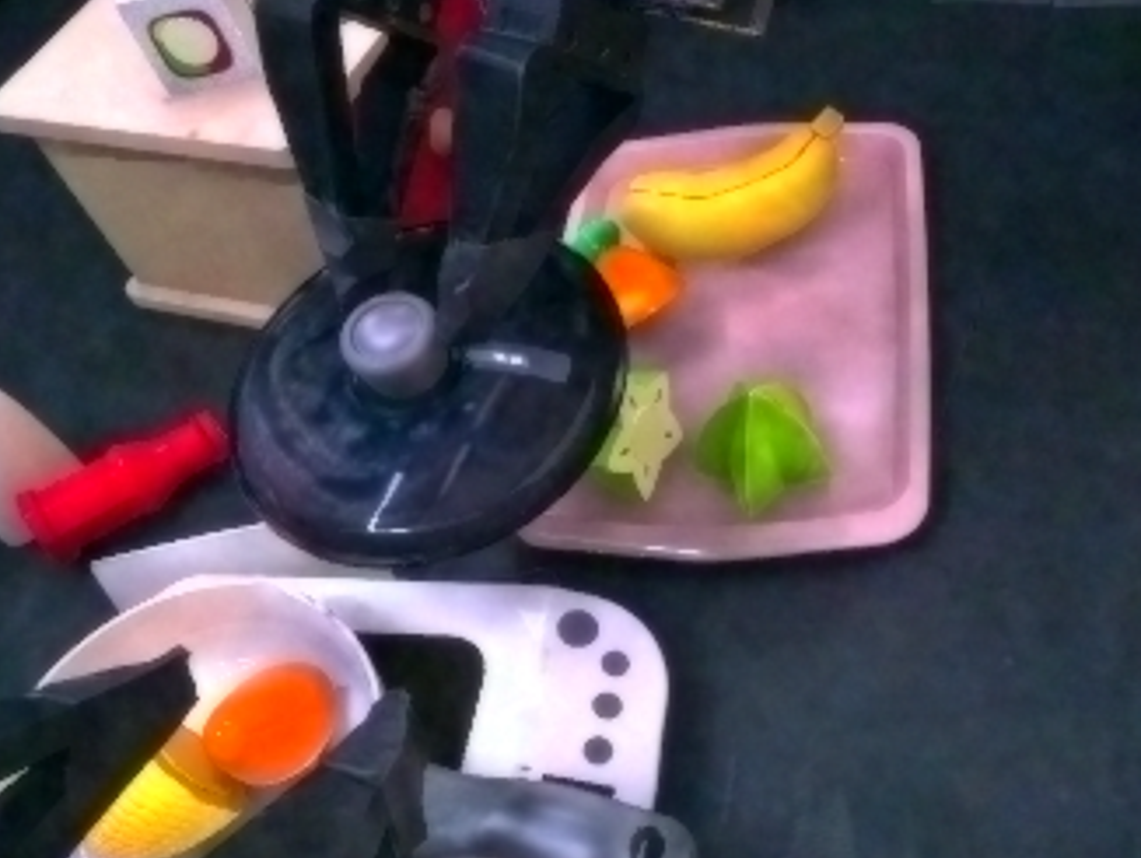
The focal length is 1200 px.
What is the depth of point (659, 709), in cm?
36.2
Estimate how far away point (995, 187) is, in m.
0.499
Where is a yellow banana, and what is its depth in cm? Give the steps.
Position in the image: (792, 194)
Opposite edges: (634, 236), (839, 163)
Size in the image = √((839 − 634)² + (236 − 163)²) = 218 px
Actual size ≈ 8.6 cm
Distance from the camera = focal length × actual size ÷ size in the image = 1200 × 8.6 ÷ 218 = 47.3 cm
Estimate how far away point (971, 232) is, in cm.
48.6
